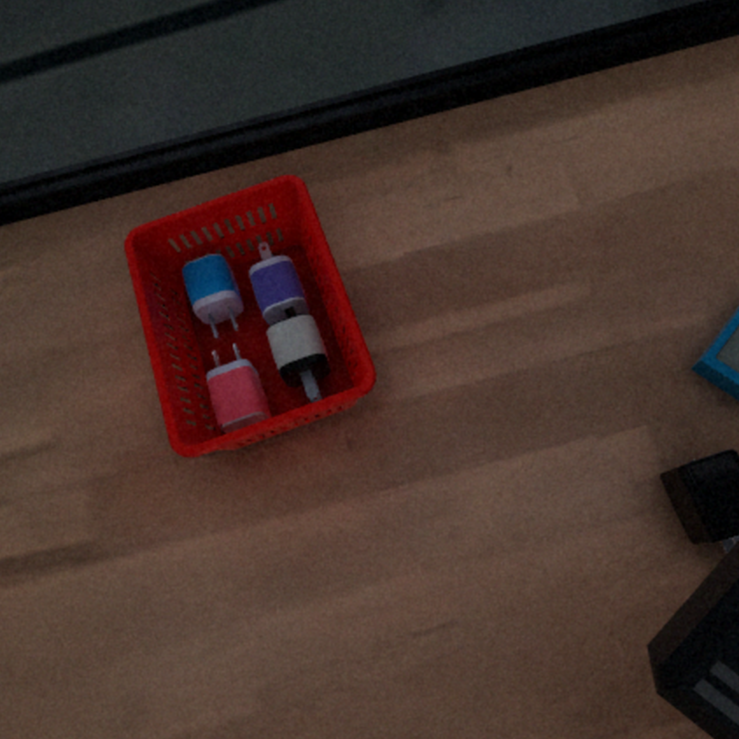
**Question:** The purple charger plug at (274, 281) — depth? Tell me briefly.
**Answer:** Roughly 35.4 centimeters.

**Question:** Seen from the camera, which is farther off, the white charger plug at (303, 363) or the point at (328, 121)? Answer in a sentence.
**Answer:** The point at (328, 121) is deeper.

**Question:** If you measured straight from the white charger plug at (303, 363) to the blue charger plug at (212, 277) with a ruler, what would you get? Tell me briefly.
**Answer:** About 8.1 centimeters apart.

